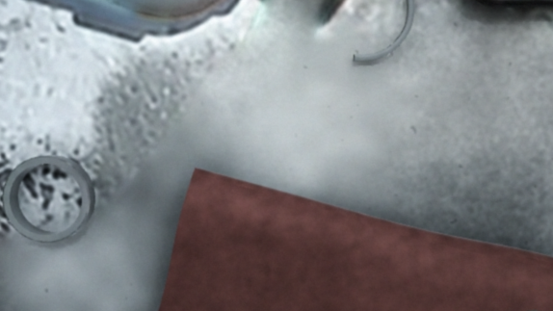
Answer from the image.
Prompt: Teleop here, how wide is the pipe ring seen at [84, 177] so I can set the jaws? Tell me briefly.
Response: 0.9 in wide.

